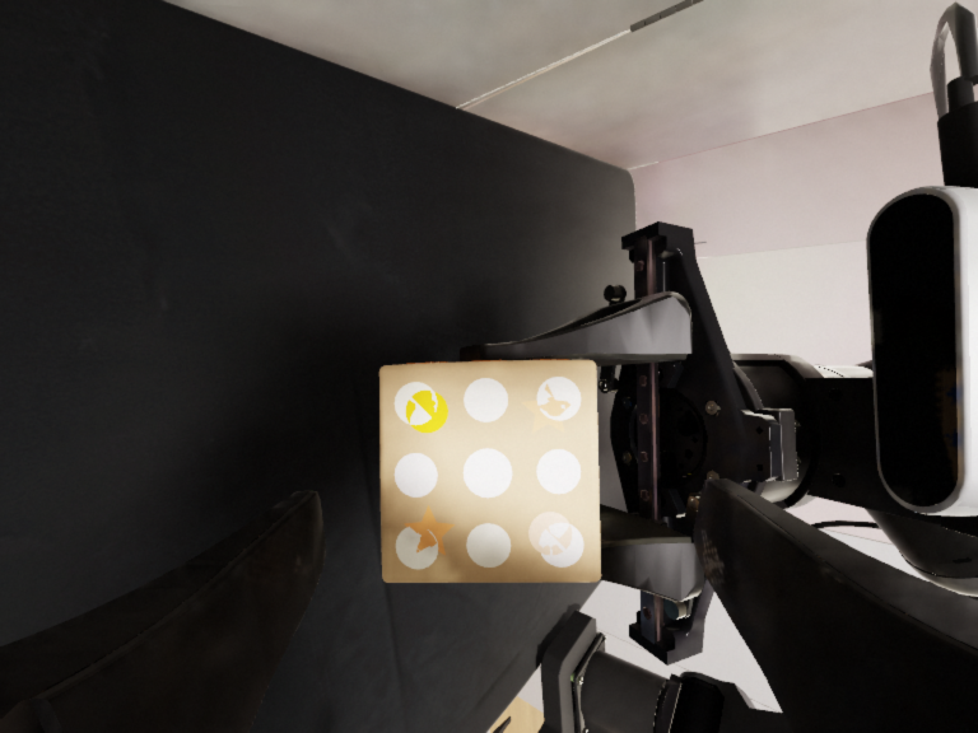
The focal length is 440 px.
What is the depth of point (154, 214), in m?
0.216
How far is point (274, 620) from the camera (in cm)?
9.2
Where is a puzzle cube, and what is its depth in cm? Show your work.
Location: (496, 509)
Opposite edges: (488, 360), (491, 582)
Apparent size = √((491 - 488)² + (582 - 360)²) = 222 px
True size ≈ 5.6 cm
Distance from the camera = focal length · true size / apparent size = 440 · 5.6 / 222 = 11.1 cm
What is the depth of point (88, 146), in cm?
19.7
